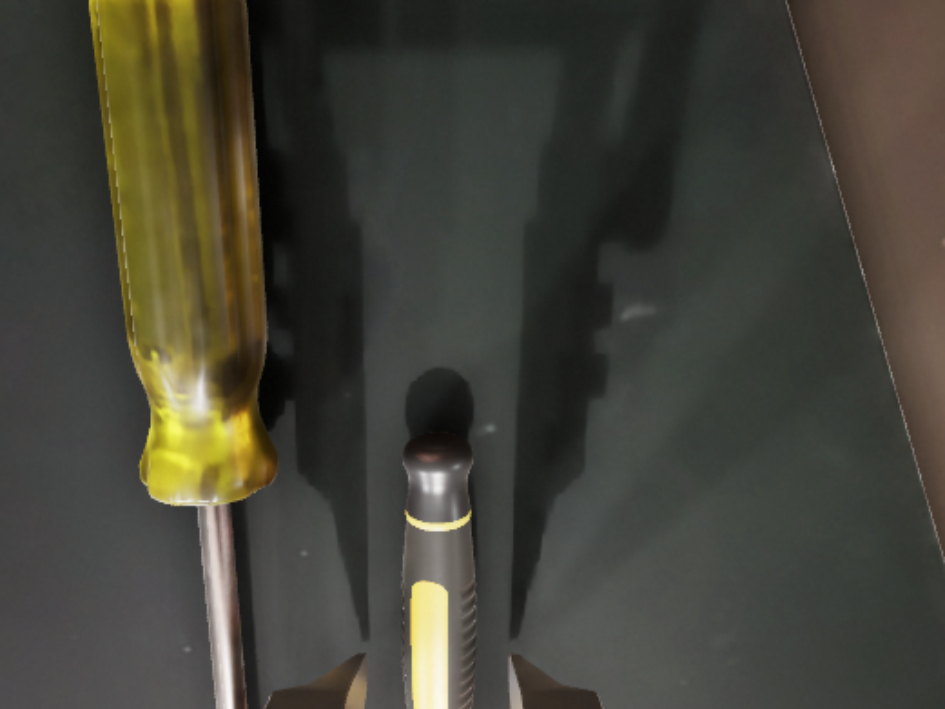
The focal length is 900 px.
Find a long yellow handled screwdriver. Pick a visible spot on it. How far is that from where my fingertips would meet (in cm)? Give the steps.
Where the fingertips would meet: at (438, 666), depth ~ 18.1 cm
Long yellow handled screwdriver: at (207, 203), depth ~ 13.5 cm
Forward = object depth - fingertip depth = 13.5 - 18.1 = -4.6 cm
Right of the fingertips ~ -3.4 cm
Down from the fingertips ~ -8.5 cm
Total distance = sqrt(forward**2 + right**2 + down**2) = sqrt((-4.6)**2 + (-3.4)**2 + (-8.5)**2) = 10.2 cm
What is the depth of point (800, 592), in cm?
18.1
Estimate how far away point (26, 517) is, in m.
0.174
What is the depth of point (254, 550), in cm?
17.7
